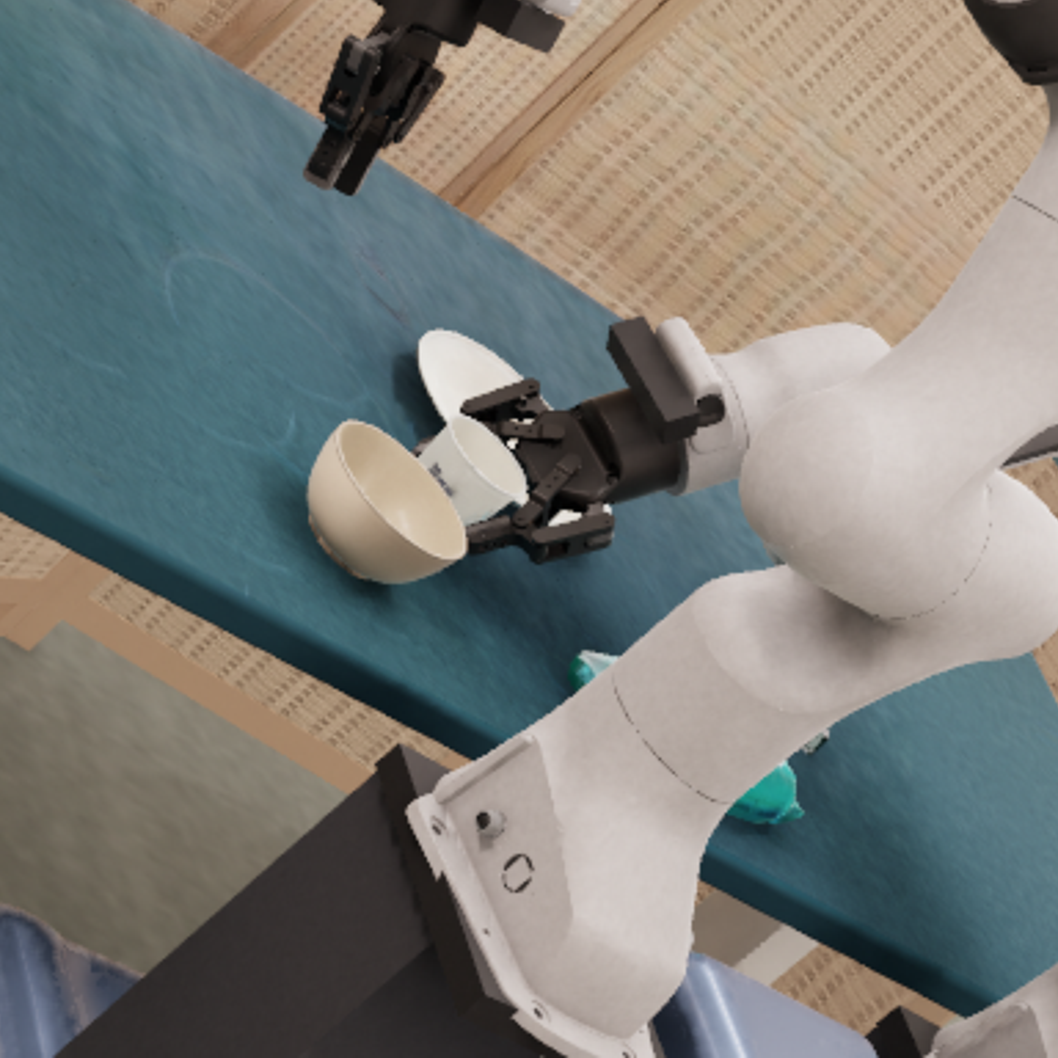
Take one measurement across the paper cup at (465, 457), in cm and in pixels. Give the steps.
True span ~ 6.6 cm
Edges: (443, 427), (501, 508)
Span in pixels = sqrt((501 - 443)**2 + (508 - 427)**2) = 100 px
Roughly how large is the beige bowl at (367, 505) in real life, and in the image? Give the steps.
True span ~ 10.7 cm
Edges: (319, 454), (437, 572)
Span in pixels = sqrt((437 - 319)**2 + (572 - 454)**2) = 167 px
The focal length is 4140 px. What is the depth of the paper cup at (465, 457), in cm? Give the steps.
Distance = focal length * true span / span in pixels = 4140 * 6.6 / 100 = 273.2 cm
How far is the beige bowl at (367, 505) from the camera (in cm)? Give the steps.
Distance = focal length * true span / span in pixels = 4140 * 10.7 / 167 = 265.3 cm
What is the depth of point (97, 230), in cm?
275.3
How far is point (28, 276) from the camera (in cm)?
261.9
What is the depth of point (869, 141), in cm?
376.1
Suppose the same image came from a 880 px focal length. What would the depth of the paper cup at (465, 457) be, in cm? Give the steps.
Distance = focal length * true span / span in pixels = 880 * 6.6 / 100 = 58.1 cm
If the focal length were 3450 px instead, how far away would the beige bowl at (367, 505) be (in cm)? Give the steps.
Distance = focal length * true span / span in pixels = 3450 * 10.7 / 167 = 221.0 cm
